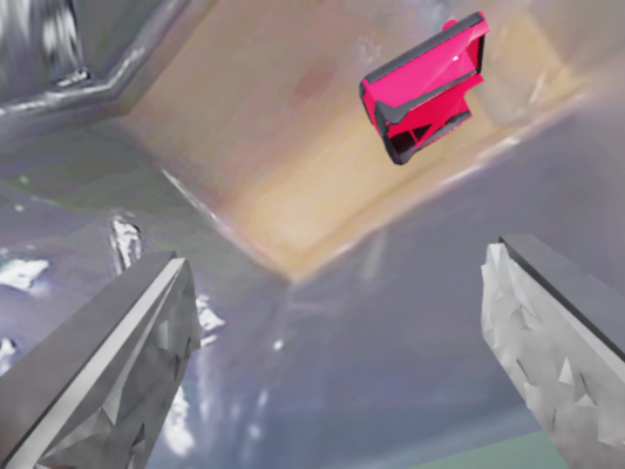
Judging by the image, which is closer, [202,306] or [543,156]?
[543,156]

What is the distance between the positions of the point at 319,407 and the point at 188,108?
30.2 centimetres

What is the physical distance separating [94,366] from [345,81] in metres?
0.405

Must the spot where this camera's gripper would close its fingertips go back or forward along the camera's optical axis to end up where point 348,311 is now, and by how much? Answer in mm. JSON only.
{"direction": "forward", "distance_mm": 315}

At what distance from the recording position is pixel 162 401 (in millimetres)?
55

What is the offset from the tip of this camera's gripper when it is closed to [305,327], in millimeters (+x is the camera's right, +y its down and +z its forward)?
(-10, 73, 346)

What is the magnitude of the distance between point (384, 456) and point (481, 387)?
7.0 cm

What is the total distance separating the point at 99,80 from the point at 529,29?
380mm

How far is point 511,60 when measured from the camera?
1.258 ft

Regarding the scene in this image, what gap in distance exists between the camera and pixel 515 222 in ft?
1.040

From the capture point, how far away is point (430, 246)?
0.366 meters

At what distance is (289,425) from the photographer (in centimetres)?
34.2

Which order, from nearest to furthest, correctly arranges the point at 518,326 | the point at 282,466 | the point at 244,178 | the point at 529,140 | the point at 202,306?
the point at 518,326 → the point at 282,466 → the point at 529,140 → the point at 202,306 → the point at 244,178

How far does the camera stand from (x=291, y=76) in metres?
0.423

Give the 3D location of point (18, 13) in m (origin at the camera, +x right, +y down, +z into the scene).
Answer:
(-0.171, -0.128, 0.277)

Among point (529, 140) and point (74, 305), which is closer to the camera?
point (74, 305)

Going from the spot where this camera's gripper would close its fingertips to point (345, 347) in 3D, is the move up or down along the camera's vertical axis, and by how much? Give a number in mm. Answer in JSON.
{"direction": "down", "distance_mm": 77}

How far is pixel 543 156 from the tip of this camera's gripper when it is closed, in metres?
0.326

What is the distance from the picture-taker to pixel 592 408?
0.040 metres

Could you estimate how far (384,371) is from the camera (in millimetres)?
310

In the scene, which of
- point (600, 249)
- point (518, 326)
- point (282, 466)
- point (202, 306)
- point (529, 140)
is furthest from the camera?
point (202, 306)

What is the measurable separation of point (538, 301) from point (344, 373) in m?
0.300

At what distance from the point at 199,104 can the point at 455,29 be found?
0.808ft

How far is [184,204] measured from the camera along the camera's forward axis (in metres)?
0.478

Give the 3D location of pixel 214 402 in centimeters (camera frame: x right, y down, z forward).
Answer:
(-7.9, 13.5, 37.9)

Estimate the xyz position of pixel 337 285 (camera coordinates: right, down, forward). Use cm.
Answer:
(2.3, 4.6, 42.7)

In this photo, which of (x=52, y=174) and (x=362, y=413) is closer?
(x=362, y=413)
